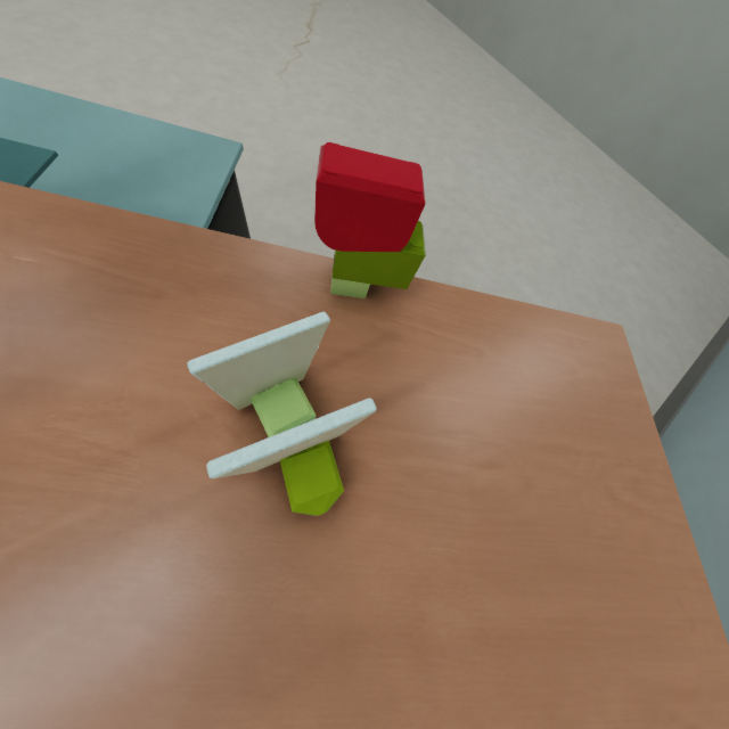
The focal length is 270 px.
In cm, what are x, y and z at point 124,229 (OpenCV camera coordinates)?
(-19.7, -11.1, 21.9)

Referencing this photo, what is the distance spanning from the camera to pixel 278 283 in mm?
229

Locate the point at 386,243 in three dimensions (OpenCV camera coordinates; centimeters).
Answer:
(1.5, -8.4, 18.3)

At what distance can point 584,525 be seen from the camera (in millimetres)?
203

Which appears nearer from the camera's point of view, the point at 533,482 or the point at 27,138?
the point at 533,482

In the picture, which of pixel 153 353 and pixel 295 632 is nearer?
pixel 295 632

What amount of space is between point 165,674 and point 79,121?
2.779 feet

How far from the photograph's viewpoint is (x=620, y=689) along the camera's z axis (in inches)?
6.59

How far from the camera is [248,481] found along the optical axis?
0.556 feet

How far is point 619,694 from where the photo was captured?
0.166 m

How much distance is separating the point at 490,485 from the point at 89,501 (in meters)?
0.255

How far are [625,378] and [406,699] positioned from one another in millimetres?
320

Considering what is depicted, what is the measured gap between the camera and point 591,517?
206mm

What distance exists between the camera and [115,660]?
0.426 feet

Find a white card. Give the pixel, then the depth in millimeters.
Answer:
[302,480], 154 millimeters

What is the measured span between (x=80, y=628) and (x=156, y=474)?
0.236 feet

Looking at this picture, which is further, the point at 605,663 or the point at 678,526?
the point at 678,526

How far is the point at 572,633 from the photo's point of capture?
0.174 m
